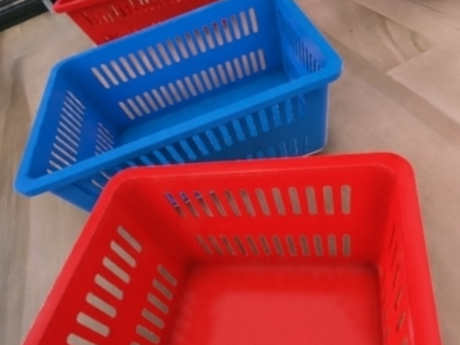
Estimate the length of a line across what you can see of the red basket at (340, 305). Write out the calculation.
Physical size ≈ 11.4 cm
Edges: (68, 257), (428, 257)
Size in the image = 428 − 68 = 360 px
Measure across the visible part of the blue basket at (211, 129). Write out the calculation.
Physical size ≈ 15.5 cm
Edges: (19, 169), (334, 51)
Size in the image = √((334 − 19)² + (169 − 51)²) = 336 px
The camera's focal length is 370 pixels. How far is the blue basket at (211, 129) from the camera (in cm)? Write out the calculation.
Distance = focal length × physical size / size in the image = 370 × 15.5 / 336 = 17.1 cm
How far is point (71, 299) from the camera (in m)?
0.12
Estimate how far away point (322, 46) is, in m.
0.17
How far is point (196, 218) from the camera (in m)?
0.16
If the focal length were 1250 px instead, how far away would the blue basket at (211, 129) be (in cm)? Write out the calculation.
Distance = focal length × physical size / size in the image = 1250 × 15.5 / 336 = 57.7 cm
